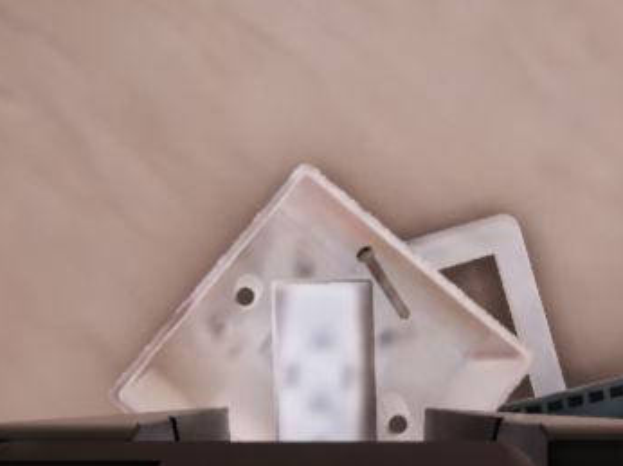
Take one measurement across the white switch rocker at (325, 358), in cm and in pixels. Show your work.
True span ≈ 3.2 cm
Endpoints: (273, 360), (374, 357)
Span in the image = sqrt((374 - 273)^2 + (360 - 357)^2) = 101 px
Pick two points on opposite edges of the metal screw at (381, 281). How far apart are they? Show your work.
True span ≈ 2.6 cm
Endpoints: (362, 248), (402, 318)
Span in the image = sqrt((402 - 362)^2 + (318 - 248)^2) = 81 px
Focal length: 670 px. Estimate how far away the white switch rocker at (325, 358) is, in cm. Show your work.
Distance = focal length * true span / span in the image = 670 * 3.2 / 101 = 21.2 cm
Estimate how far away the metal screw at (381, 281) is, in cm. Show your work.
Distance = focal length * true span / span in the image = 670 * 2.6 / 81 = 21.5 cm
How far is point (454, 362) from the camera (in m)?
0.218
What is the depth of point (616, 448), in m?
0.085
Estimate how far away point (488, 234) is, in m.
0.220
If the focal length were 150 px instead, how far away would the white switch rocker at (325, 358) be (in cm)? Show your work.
Distance = focal length * true span / span in the image = 150 * 3.2 / 101 = 4.8 cm
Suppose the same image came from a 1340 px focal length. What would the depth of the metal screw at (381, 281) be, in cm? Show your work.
Distance = focal length * true span / span in the image = 1340 * 2.6 / 81 = 43.0 cm
